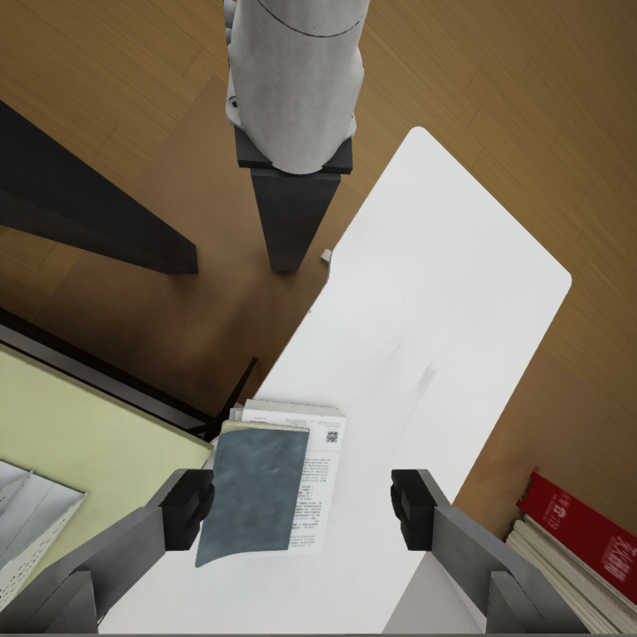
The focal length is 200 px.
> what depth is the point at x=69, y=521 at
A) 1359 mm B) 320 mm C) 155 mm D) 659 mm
B
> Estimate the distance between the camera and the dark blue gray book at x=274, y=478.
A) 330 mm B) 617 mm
A
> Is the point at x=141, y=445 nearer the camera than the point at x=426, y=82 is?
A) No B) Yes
B
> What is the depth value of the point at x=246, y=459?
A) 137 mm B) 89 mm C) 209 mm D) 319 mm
D
